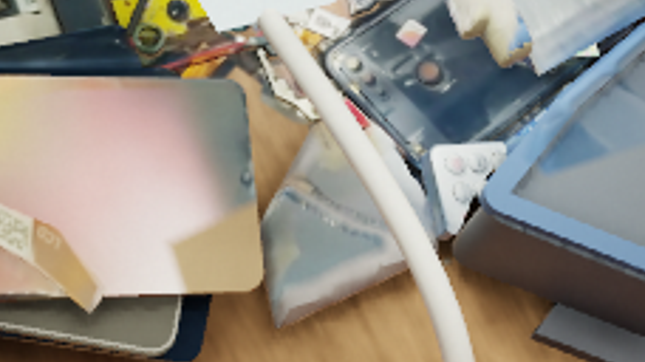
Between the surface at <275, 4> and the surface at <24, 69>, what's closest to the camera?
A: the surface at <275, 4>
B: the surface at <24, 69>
A: the surface at <275, 4>

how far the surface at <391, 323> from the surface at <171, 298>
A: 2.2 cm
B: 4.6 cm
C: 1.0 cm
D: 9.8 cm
D: 9.8 cm

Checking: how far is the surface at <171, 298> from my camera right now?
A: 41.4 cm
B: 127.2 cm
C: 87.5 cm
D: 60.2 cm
A: 41.4 cm

